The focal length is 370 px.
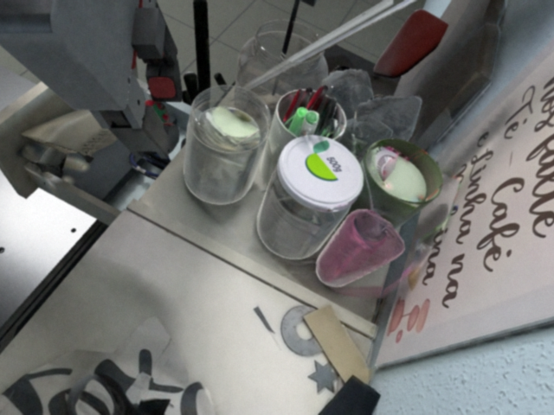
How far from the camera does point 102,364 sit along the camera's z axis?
32.2 cm

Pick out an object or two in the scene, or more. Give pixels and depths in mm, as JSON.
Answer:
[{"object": "grey ring", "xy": [296, 343], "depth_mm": 370}, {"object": "white jar lid", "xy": [302, 162], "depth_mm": 346}, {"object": "clear jar", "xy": [206, 164], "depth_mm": 380}, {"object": "grey star", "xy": [322, 378], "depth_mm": 359}]

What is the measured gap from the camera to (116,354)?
0.33 meters

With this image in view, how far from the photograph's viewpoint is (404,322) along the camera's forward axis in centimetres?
33.8

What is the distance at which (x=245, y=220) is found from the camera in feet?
1.46

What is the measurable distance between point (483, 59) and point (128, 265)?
49.8cm

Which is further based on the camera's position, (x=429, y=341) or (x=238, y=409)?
(x=238, y=409)

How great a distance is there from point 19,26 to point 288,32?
294 millimetres

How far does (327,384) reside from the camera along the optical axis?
35.8 cm

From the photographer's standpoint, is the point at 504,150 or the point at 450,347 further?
the point at 504,150

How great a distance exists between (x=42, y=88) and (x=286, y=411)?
0.49m

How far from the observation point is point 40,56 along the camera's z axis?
9.93 inches

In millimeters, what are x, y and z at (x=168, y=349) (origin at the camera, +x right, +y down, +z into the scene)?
(-101, 132, 340)

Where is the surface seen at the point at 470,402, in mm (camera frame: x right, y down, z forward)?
(110, 111, 214)

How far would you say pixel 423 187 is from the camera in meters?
0.39

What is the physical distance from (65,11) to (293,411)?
14.41 inches

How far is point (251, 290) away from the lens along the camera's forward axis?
0.39 m

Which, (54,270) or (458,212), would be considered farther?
(54,270)
